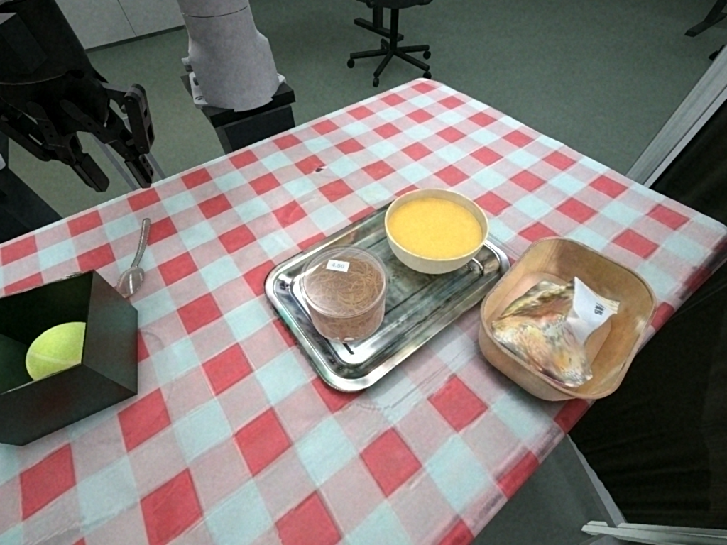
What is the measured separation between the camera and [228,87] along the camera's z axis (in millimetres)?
576

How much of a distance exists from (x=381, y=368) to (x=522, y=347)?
0.13m

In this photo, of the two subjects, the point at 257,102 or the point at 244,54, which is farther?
the point at 257,102

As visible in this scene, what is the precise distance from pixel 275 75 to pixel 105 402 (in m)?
0.61

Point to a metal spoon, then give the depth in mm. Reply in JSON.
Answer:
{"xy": [125, 284], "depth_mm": 383}

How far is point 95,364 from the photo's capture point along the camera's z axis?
0.26 meters

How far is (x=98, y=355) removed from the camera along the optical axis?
0.27 meters

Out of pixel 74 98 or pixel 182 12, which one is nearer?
pixel 74 98

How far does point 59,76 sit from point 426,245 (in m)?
0.36

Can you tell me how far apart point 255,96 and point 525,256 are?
0.55m

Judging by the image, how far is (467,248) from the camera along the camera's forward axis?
356mm

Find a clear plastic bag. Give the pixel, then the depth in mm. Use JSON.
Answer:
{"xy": [556, 318], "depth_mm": 276}

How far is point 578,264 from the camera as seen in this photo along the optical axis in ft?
1.16

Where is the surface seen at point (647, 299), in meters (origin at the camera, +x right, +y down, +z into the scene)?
(0.272, 0.026, 0.307)

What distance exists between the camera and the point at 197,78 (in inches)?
22.54

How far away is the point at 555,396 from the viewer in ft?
0.91

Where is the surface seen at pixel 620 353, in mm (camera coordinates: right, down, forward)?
(229, 72, 285)

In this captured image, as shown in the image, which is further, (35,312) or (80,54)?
(35,312)

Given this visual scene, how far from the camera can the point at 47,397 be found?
0.26 meters

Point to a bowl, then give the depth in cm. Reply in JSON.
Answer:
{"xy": [402, 252], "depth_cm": 34.5}
